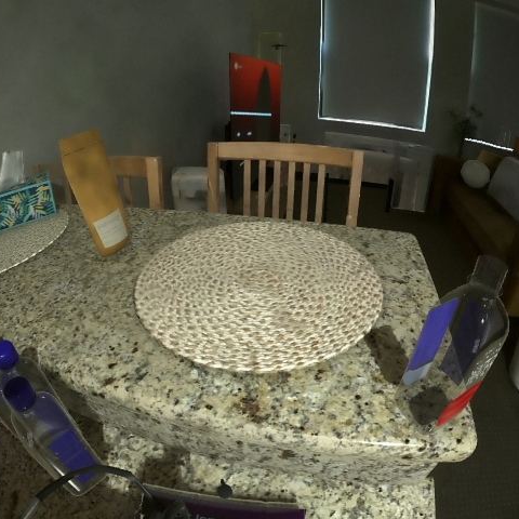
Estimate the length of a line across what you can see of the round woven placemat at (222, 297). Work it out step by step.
Physical size: about 36.0 cm
Endpoints: (133, 297), (382, 297)
Size in the image = 382 - 133 = 249 px
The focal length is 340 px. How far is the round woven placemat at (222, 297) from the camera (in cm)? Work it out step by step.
Distance = focal length * physical size / size in the image = 340 * 36.0 / 249 = 49.2 cm
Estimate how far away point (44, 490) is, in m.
0.14
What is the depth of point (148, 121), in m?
1.69
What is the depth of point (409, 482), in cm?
32.4
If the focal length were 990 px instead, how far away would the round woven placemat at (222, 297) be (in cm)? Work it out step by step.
Distance = focal length * physical size / size in the image = 990 * 36.0 / 249 = 143.1 cm
